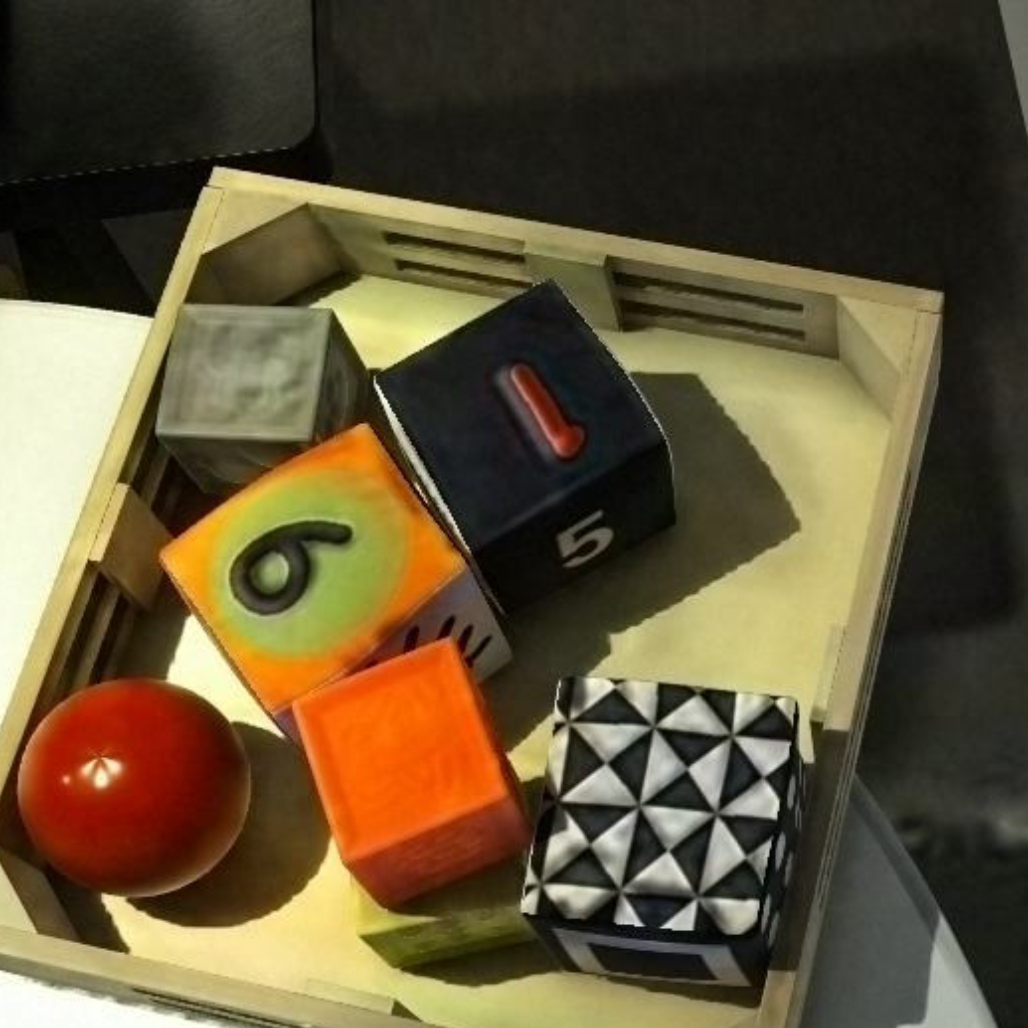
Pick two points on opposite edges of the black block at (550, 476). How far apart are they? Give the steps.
True size: about 10.2 cm
Endpoints: (465, 324), (601, 566)
Apparent size = sqrt((601 - 465)^2 + (566 - 324)^2) = 278 px
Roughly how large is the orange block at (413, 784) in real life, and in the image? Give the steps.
True size: about 7.6 cm
Endpoints: (367, 668), (452, 880)
Apparent size = sqrt((452 - 367)^2 + (880 - 668)^2) = 228 px
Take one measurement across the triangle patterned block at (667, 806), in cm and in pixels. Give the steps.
True size: about 10.0 cm
Endpoints: (648, 980), (682, 684)
Apparent size = sqrt((682 - 648)^2 + (980 - 684)^2) = 298 px
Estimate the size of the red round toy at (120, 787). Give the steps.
True size: about 7.4 cm
Endpoints: (17, 787), (250, 787)
Apparent size = 250 - 17 = 233 px
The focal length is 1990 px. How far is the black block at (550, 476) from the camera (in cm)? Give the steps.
Distance from the camera = focal length * true size / apparent size = 1990 * 10.2 / 278 = 73.0 cm
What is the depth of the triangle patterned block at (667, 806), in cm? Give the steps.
Distance from the camera = focal length * true size / apparent size = 1990 * 10.0 / 298 = 66.8 cm
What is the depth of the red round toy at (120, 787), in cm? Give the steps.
Distance from the camera = focal length * true size / apparent size = 1990 * 7.4 / 233 = 63.2 cm
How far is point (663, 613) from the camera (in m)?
0.726
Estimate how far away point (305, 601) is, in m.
0.650
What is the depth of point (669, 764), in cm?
62.1
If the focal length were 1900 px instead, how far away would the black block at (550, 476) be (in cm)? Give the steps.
Distance from the camera = focal length * true size / apparent size = 1900 * 10.2 / 278 = 69.7 cm
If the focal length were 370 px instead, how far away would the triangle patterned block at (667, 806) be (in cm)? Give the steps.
Distance from the camera = focal length * true size / apparent size = 370 * 10.0 / 298 = 12.4 cm
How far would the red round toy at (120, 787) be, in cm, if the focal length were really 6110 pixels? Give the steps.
Distance from the camera = focal length * true size / apparent size = 6110 * 7.4 / 233 = 194.1 cm
